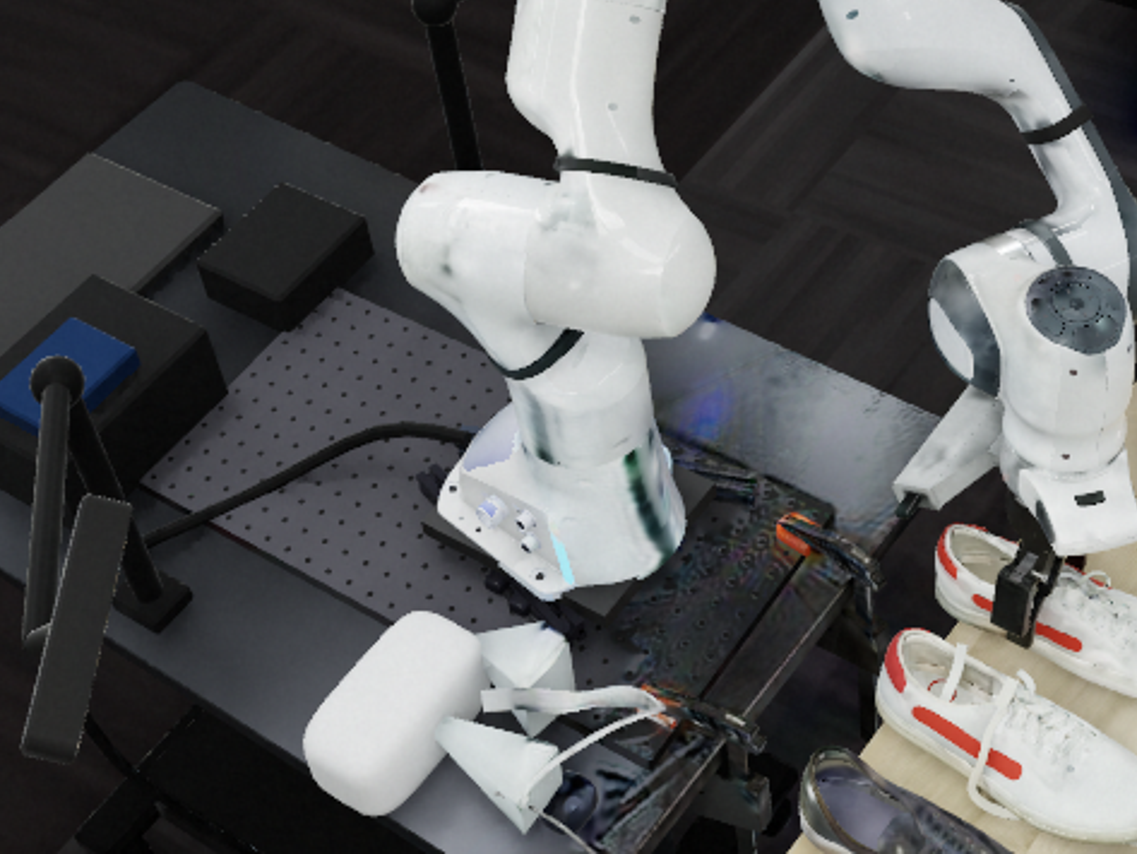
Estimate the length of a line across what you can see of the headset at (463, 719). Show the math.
True size ≈ 23.4 cm
Edge pixels: (322, 704), (605, 734)
Size in the image = √((605 - 322)² + (734 - 704)²) = 285 px
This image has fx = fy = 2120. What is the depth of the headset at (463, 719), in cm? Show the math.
Distance = focal length · true size / size in the image = 2120 · 23.4 / 285 = 174.1 cm
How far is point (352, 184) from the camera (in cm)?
230.5
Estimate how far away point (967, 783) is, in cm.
166.0
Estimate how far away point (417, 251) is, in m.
1.621
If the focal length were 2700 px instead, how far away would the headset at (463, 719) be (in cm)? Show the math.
Distance = focal length · true size / size in the image = 2700 · 23.4 / 285 = 221.7 cm
